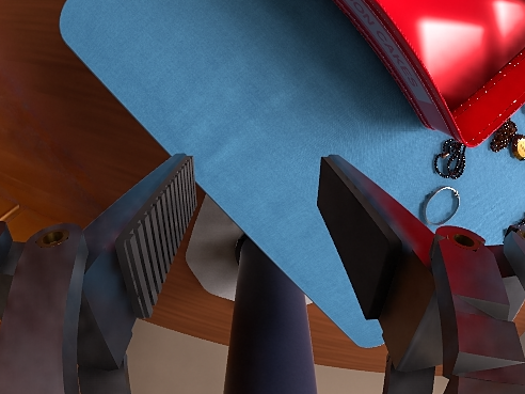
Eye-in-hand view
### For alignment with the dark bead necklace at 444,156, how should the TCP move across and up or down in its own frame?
19.4 cm right, then 1.9 cm down.

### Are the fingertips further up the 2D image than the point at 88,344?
Yes.

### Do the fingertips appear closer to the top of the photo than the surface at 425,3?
No.

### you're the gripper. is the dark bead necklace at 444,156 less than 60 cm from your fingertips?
Yes.

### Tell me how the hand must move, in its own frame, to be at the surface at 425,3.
15.6 cm right, then 13.0 cm up, then 14.8 cm forward.

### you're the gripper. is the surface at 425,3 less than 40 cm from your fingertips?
Yes.

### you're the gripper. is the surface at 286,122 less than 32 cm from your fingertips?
Yes.

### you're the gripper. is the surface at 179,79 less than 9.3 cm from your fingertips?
No.

